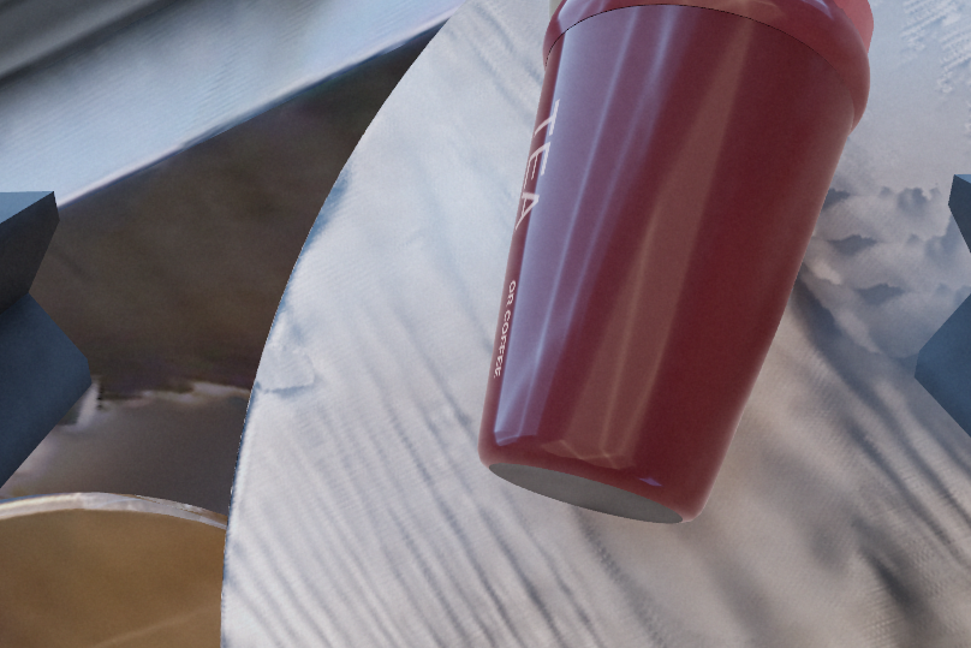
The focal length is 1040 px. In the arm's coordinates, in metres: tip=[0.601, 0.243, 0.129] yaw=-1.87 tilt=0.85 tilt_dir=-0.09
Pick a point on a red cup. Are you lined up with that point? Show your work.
Red cup: pixel (677, 160)
Spot straight below the gripper: (664, 613)
Gap right in the image ~ 0.016 m
Gap up in the image ~ 0.091 m
Image right, in the arm's axes = (cos(yaw), sin(yaw)) = (cos(-1.87), sin(-1.87)) = (-0.295, -0.956)
Image up, in the arm's axes = (-sin(yaw), cos(yaw)) = (0.956, -0.295)
Move = gap right * image right + gap up * image up = 0.016 * (-0.295, -0.956) + 0.091 * (0.956, -0.295) = (0.082, -0.042) m
New position = tip + move = (0.601, 0.243) + (0.082, -0.042) = (0.683, 0.201) m
Distance to move = sqrt(0.082**2 + (-0.042)**2) = 0.092 m
Lined up (within 0.02 m)? 0.092 >= 0.02, so no
